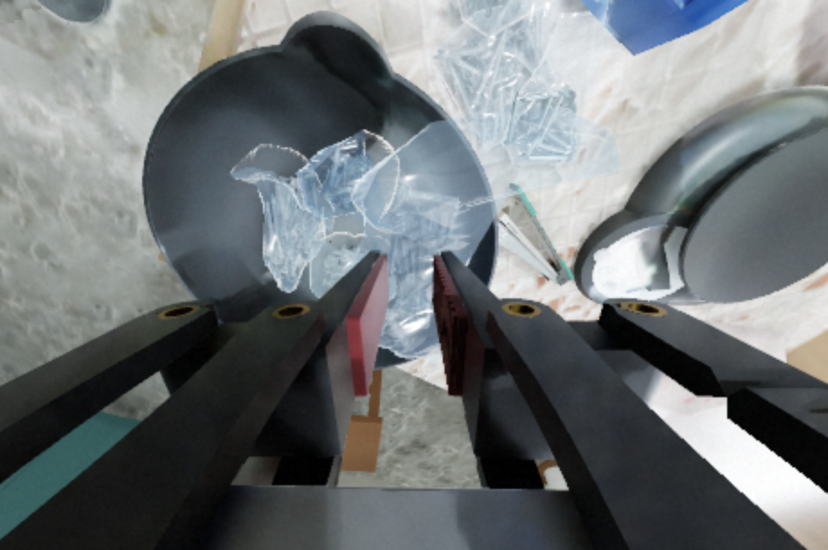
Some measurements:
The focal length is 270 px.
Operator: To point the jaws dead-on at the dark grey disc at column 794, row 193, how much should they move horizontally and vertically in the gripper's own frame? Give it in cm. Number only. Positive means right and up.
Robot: [23.6, 3.4]
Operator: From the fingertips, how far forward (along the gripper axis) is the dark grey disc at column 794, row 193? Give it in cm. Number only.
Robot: 7.1
